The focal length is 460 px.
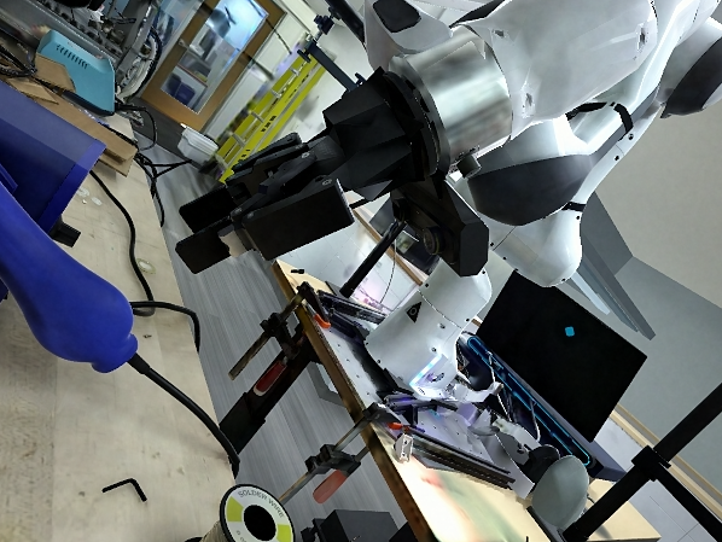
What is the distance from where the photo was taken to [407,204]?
378mm

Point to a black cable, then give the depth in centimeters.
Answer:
(197,408), 36.2 centimeters

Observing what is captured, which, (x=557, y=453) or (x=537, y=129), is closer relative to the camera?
(x=537, y=129)

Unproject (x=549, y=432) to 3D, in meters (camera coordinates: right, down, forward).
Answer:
(0.431, 0.369, 1.054)

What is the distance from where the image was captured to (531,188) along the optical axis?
1.263 feet

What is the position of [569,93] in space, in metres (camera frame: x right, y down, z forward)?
(0.136, -0.116, 0.303)

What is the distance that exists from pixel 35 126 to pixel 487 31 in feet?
0.988

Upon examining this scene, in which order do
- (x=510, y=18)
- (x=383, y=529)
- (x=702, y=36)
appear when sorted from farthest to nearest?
(x=383, y=529), (x=702, y=36), (x=510, y=18)

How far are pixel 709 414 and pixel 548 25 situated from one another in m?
0.732

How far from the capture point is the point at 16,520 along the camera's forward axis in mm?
248

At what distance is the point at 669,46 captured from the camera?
1.532 ft

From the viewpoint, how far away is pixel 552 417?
3.484ft

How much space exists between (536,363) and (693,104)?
683 millimetres

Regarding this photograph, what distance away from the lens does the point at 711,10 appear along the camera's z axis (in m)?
0.507

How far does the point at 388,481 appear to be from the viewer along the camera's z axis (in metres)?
0.633

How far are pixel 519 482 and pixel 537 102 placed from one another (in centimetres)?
71.3

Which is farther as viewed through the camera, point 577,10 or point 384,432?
point 384,432

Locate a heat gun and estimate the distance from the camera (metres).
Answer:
(86, 310), 0.293 metres

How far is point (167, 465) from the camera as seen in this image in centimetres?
34.4
